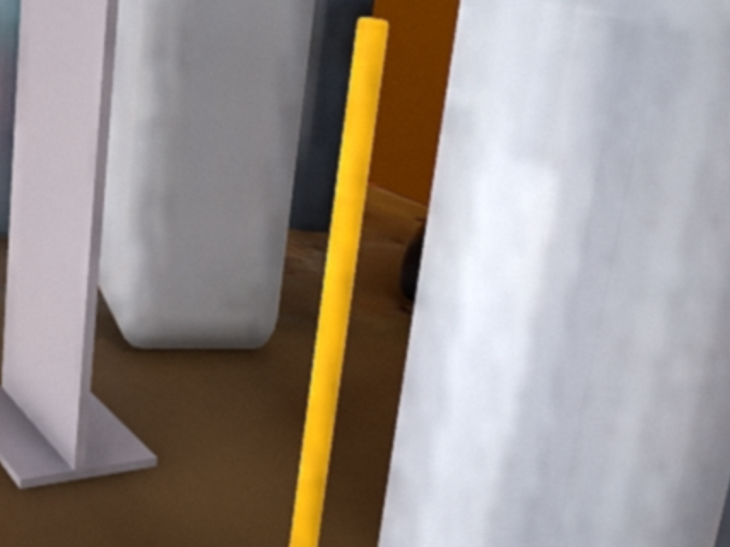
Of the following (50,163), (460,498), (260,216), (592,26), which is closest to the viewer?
(592,26)

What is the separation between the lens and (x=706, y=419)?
0.15m

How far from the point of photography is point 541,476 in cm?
14.6

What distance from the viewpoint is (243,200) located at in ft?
1.32

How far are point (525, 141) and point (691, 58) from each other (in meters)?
0.02

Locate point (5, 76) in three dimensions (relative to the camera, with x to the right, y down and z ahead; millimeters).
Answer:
(-162, -89, 505)

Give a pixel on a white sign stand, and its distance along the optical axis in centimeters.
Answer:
[74,65], 29.5 centimeters

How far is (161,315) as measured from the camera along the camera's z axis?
405 mm

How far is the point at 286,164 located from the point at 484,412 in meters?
0.27

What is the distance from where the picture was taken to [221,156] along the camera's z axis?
0.40 metres

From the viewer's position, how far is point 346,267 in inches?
8.83

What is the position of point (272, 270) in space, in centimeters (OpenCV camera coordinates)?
(-3.4, -0.1, 41.6)

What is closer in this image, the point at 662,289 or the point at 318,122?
the point at 662,289

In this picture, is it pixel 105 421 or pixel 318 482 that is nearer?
pixel 318 482

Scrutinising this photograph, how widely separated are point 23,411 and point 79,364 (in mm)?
51

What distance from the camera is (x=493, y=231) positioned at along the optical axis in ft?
0.47

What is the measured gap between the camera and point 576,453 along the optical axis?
0.14m
